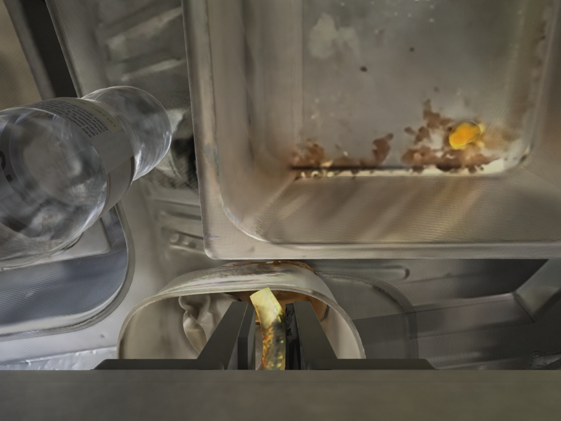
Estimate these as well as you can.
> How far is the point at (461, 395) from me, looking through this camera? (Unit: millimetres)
68 mm
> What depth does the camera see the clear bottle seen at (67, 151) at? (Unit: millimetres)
173 mm
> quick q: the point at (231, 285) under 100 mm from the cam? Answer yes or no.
no
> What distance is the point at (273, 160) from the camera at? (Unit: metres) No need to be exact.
0.33 m
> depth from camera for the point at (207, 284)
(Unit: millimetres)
301 mm
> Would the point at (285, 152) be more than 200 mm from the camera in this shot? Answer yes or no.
yes
